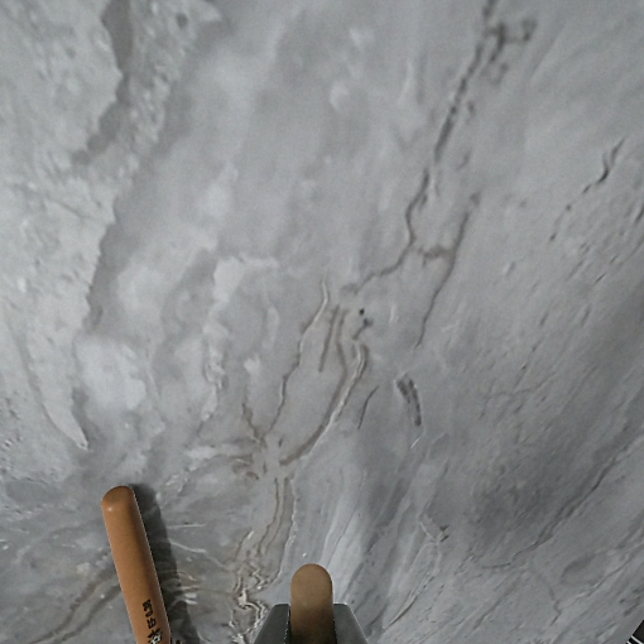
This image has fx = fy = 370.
In this image, which is closer: the spot at x=240, y=128 or the spot at x=398, y=568? spot at x=240, y=128
Let me know the depth of the orange pen at x=149, y=602. (in centimeters) 12.5
What is the distance between the orange pen at x=149, y=602 and the spot at x=398, y=568, measured point to point? (in centimeters) 10.5
How do the spot at x=86, y=71 and the spot at x=245, y=595 compare, which is closer to the camera? spot at x=86, y=71
Would the spot at x=301, y=604 be farther from the viewpoint than the spot at x=152, y=416? Write 1 for yes and 0 for no. 0
depth from camera for the spot at x=506, y=339
(in centimeters) 12.4
